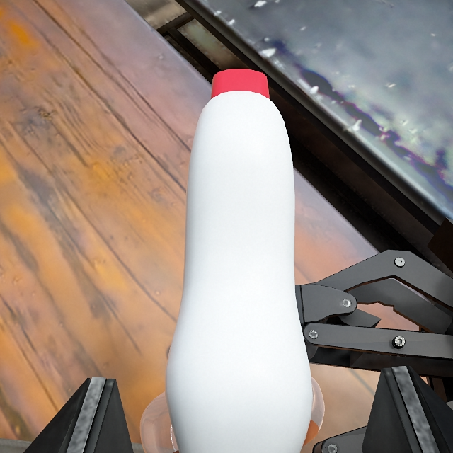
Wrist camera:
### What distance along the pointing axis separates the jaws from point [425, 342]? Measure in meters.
around 0.042 meters

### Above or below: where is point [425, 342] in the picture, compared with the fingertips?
above

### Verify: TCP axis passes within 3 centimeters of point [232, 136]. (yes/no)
no

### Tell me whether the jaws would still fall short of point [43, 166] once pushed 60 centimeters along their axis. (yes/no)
no

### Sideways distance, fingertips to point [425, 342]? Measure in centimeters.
right: 5.8 centimeters

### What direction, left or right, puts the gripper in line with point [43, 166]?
left

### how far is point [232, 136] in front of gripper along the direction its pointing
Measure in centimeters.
around 3.1 centimeters

